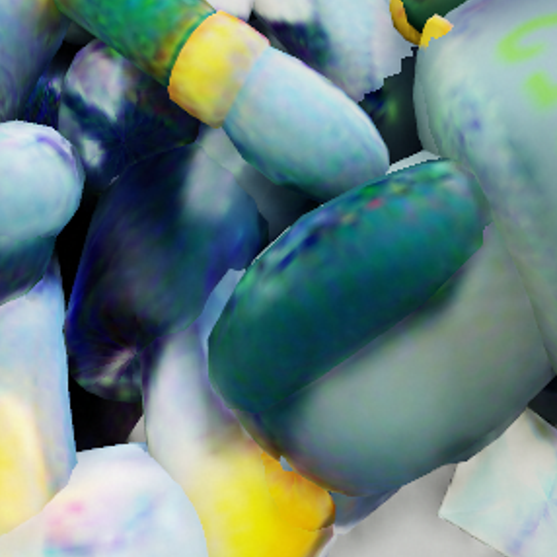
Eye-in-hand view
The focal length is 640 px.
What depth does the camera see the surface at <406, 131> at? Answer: 14.9 centimetres.
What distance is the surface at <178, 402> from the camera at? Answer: 13.2 centimetres.
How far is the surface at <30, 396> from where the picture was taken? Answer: 12.1 centimetres.
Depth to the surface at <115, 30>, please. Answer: 12.5 centimetres.
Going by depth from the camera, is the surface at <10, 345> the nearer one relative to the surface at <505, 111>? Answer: No.
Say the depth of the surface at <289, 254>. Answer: 11.3 centimetres.
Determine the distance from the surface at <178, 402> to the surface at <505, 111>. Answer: 8.6 centimetres.
